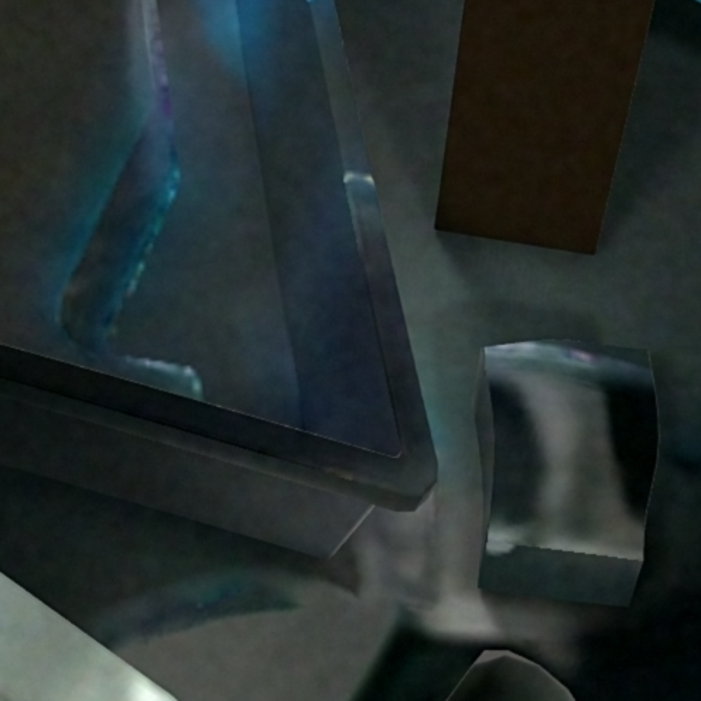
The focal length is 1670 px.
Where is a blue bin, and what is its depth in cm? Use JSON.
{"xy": [28, 14], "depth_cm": 59.2}
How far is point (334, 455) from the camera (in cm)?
41.8
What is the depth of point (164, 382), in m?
0.509
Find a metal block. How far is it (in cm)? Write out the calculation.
Position in the image: (556, 530)
Edge pixels: (548, 597), (573, 340)
Size in the image = √((573 − 548)² + (597 − 340)²) = 258 px
Actual size ≈ 7.7 cm
Distance = focal length × actual size / size in the image = 1670 × 7.7 / 258 = 49.8 cm
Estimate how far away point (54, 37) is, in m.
0.588
